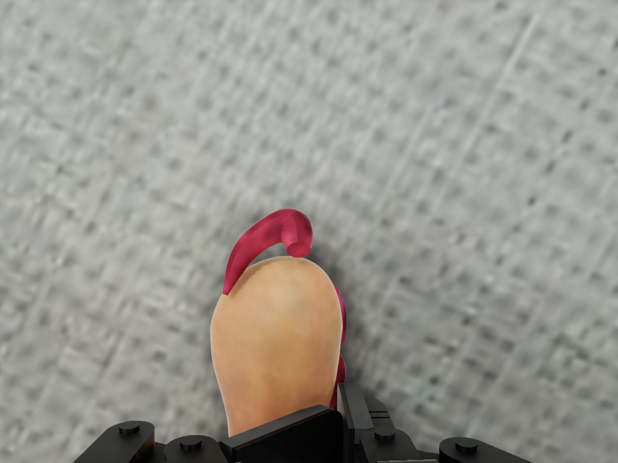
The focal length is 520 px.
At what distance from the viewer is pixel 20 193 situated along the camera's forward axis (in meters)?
0.173

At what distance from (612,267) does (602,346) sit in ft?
0.087

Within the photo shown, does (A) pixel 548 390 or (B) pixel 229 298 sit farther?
(A) pixel 548 390

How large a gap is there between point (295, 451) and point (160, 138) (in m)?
0.105

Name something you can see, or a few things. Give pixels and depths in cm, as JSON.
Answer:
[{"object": "orange rubber chicken", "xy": [296, 305], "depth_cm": 14.1}]

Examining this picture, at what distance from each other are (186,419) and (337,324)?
6.8 centimetres

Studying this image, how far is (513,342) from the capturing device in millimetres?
176

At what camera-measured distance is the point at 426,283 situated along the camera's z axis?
17.5 centimetres

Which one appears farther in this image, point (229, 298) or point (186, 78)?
point (186, 78)

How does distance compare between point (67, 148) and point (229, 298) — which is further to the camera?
point (67, 148)

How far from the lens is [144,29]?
17.0 cm

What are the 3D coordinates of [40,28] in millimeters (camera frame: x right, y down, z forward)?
(-87, -66, 170)

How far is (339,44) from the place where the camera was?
170mm

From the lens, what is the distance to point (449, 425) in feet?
0.582

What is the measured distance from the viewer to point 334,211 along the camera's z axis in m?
0.173

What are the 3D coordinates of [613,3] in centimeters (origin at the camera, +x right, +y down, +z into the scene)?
(9.9, -7.4, 17.0)

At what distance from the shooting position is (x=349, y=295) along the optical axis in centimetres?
17.5
